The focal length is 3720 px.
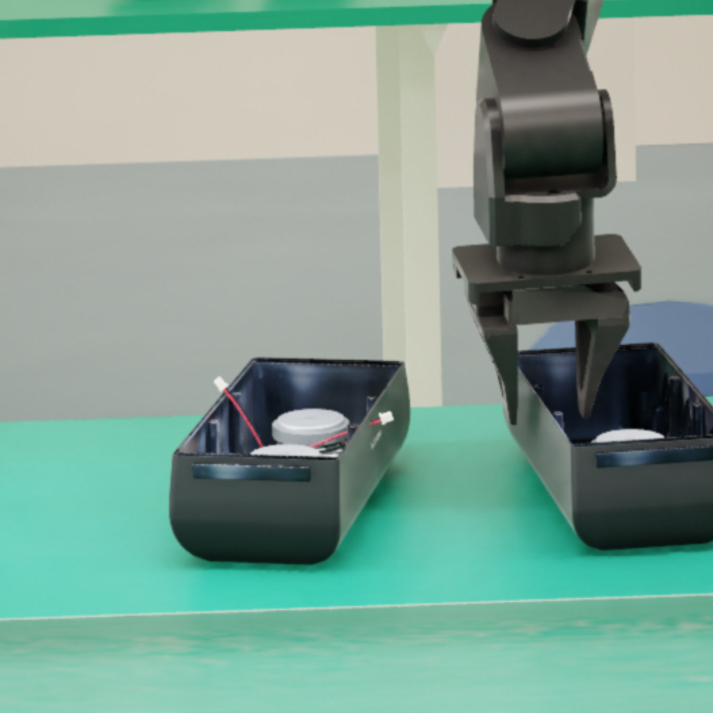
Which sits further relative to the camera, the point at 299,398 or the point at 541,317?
the point at 299,398

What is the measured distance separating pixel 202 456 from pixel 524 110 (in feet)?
0.884

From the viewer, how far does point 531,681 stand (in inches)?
75.85

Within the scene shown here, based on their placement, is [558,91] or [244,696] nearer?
[244,696]

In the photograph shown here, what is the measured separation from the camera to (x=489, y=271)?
2.164 metres

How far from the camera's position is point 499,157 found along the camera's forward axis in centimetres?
213.0

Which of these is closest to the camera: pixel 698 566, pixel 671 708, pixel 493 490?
pixel 671 708

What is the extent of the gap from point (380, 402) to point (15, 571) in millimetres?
248

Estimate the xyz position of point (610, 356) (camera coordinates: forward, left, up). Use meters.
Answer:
(2.183, -0.149, 0.000)

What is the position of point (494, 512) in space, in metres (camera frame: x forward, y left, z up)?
(2.206, -0.082, -0.092)

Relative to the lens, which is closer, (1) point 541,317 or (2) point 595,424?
(1) point 541,317

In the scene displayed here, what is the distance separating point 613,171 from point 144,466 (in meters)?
0.374

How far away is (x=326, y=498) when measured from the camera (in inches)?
82.32

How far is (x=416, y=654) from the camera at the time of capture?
77.60 inches

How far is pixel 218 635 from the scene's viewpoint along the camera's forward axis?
79.07 inches

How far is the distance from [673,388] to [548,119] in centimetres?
21.3

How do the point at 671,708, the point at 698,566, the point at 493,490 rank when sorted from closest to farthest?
the point at 671,708 → the point at 698,566 → the point at 493,490

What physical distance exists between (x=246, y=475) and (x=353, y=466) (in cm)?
6.9

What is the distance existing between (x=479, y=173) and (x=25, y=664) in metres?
0.412

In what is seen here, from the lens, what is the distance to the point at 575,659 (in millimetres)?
1957

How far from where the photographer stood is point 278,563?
2120 mm

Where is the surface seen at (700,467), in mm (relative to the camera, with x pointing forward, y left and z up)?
(2112, -195, -63)

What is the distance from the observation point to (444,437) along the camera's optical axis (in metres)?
2.360
